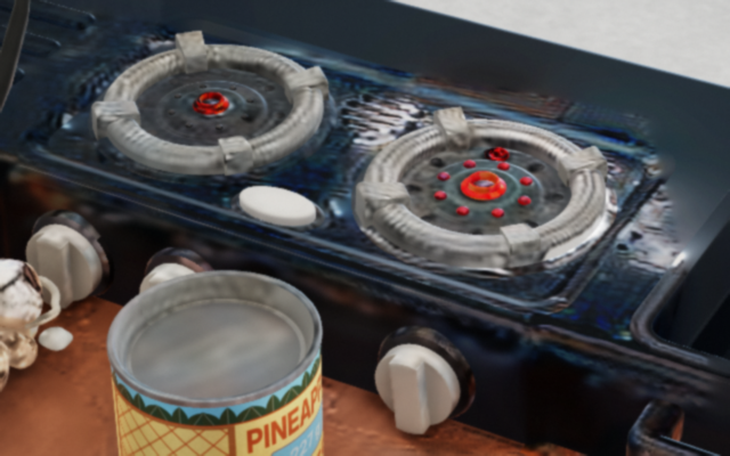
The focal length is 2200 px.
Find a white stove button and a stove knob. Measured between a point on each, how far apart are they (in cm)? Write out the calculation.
White stove button: at (298, 214), depth ~ 74.7 cm
Stove knob: at (411, 377), depth ~ 70.3 cm
Difference in the image plane ~ 6.4 cm
Depth difference = 74.7 - 70.3 = 4.4 cm
Straight-line distance = sqrt(difference in the image plane**2 + depth difference**2) = sqrt(6.4**2 + 4.4**2) = 7.8 cm
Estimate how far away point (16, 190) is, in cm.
77.7
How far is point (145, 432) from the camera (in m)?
0.664
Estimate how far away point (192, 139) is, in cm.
79.0
